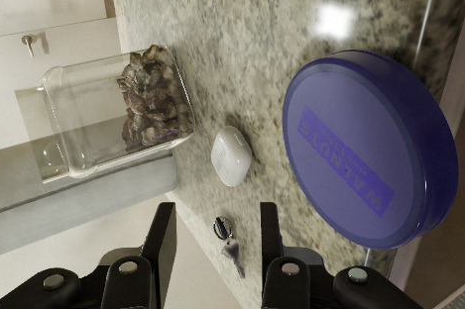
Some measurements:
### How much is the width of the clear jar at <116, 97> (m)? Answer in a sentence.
The clear jar at <116, 97> is approximately 0.116 m in width.

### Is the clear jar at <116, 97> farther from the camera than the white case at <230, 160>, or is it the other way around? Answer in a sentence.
Of the clear jar at <116, 97> and the white case at <230, 160>, the more remote from the camera is the clear jar.

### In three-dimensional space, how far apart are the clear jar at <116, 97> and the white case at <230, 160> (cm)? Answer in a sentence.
Going straight from the clear jar at <116, 97> to the white case at <230, 160> covers 15.2 cm.

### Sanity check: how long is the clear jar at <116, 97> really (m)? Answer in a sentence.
The longest measurement of the clear jar at <116, 97> is around 0.165 m.

